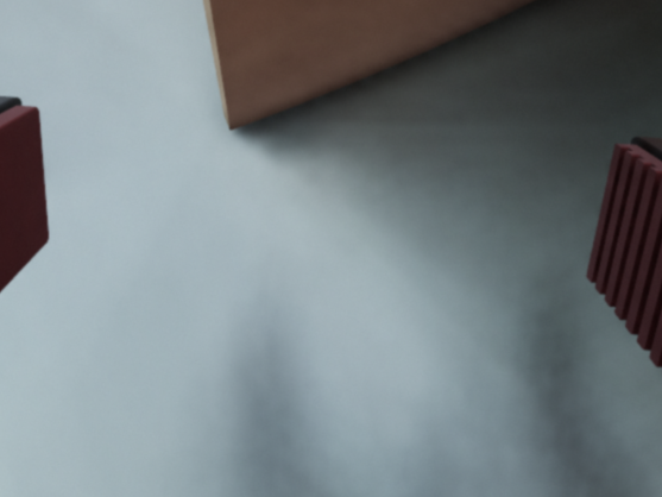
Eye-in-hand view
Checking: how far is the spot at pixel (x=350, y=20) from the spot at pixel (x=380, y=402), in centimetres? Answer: 12.6 cm.
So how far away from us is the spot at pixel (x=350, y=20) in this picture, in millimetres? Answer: 215 mm.
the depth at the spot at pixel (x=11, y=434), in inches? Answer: 9.7 in.
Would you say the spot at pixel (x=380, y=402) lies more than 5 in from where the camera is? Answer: Yes.
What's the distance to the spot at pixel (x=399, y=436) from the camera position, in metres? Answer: 0.257 m.
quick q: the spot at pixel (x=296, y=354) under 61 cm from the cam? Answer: Yes.
